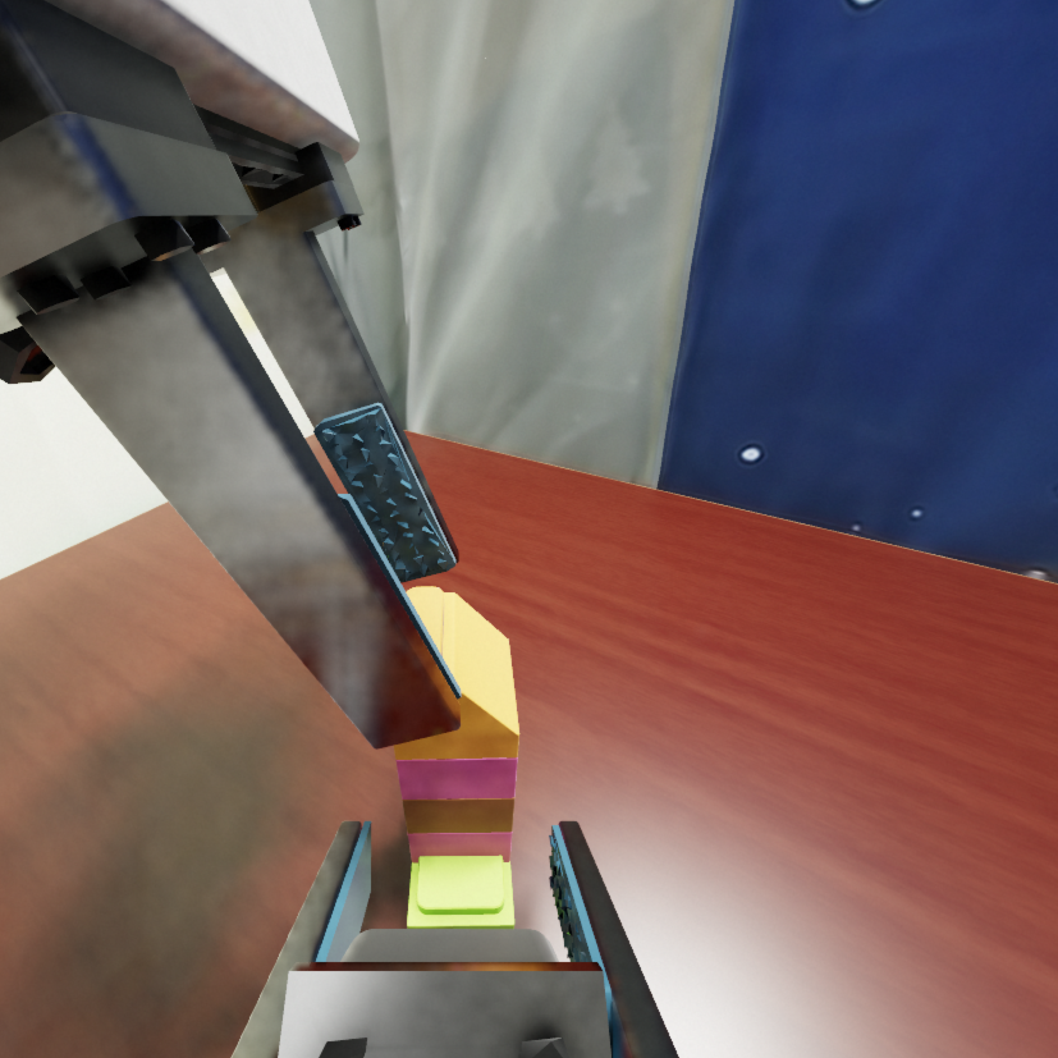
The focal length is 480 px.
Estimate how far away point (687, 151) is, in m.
0.337
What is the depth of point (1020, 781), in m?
0.220
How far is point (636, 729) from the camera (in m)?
0.245
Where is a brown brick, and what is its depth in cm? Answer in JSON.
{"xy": [476, 814], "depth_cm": 13.8}
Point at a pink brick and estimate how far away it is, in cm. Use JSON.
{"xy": [433, 779], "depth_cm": 12.9}
